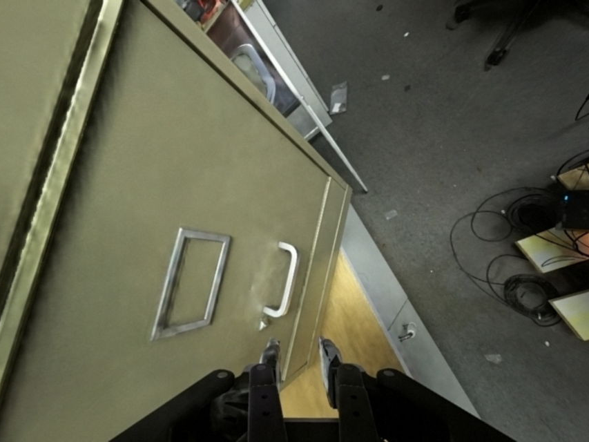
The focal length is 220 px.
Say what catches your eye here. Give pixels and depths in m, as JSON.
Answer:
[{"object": "clear bag", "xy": [338, 93], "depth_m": 1.630}]

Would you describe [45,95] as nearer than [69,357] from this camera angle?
Yes

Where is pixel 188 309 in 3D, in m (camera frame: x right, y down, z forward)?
(-0.094, 0.077, 0.190)

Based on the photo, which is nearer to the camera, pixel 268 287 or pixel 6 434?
pixel 6 434

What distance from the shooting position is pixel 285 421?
8.2 centimetres

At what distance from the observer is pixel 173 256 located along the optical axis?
0.557ft

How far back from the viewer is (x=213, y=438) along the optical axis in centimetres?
9.6

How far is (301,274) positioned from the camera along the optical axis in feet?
1.170

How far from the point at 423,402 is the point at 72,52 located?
8.93 inches

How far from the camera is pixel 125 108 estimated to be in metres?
0.131

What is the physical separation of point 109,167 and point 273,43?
121.7cm

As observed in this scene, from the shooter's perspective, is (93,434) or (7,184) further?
(93,434)

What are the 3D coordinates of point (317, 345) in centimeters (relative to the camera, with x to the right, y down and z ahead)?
(4.6, 26.0, 45.6)

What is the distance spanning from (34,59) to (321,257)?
0.376 metres

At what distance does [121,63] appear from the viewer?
0.415 feet

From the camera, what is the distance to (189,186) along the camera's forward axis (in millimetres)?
173

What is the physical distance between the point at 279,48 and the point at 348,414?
134.8 cm

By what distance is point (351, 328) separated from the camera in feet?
1.435
